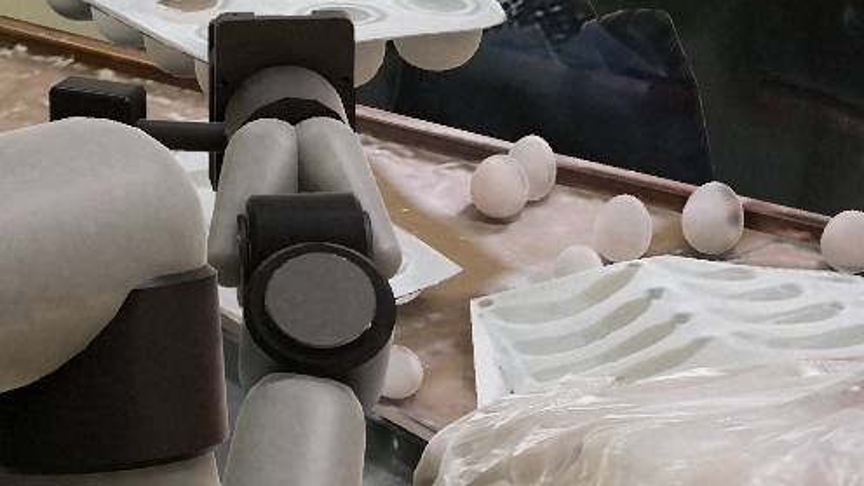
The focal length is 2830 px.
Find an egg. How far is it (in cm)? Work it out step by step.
Position in the image: (723, 213)
Endpoints: (713, 182), (713, 254)
Size in pixels = 254 − 182 = 72 px
Real size ≈ 4.9 cm
Distance from the camera = focal length × real size ÷ size in pixels = 2830 × 4.9 ÷ 72 = 192.6 cm
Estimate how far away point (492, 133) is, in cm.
287.9
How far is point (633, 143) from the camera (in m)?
2.763
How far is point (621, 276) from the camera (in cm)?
183.5
